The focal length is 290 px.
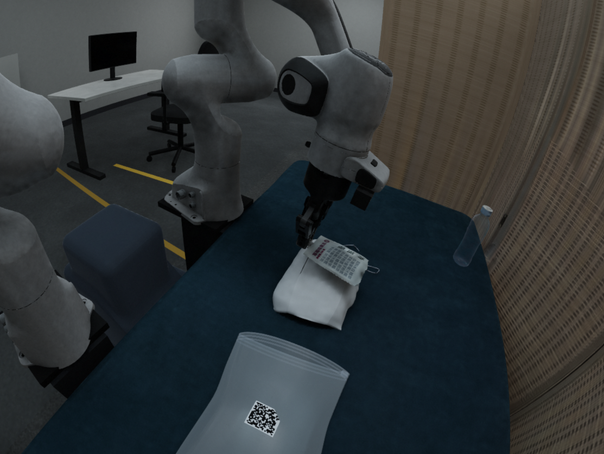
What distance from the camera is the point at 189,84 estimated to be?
468mm

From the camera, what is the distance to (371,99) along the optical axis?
0.341 metres

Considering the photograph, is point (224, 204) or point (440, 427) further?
point (224, 204)

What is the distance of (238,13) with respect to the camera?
469 mm

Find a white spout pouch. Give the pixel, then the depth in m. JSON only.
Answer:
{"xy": [322, 250], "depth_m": 0.532}

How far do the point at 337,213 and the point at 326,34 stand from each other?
496 mm

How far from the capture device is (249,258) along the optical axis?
620 mm

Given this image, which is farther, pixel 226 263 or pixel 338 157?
pixel 226 263

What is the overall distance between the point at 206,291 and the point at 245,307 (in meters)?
0.083

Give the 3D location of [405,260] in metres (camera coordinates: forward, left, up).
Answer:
(0.704, -0.265, -0.086)

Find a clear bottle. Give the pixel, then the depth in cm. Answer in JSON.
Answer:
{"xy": [471, 238], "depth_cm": 67.1}

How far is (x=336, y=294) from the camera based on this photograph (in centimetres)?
51.6

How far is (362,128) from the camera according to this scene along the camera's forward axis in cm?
36.9

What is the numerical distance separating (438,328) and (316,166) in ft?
1.375

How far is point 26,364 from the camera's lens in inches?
10.89

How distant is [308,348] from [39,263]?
43.4cm

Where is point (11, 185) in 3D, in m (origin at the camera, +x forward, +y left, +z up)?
(0.183, 0.291, 0.040)

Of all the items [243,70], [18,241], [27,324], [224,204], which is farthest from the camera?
[224,204]

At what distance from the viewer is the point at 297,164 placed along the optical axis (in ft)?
3.469
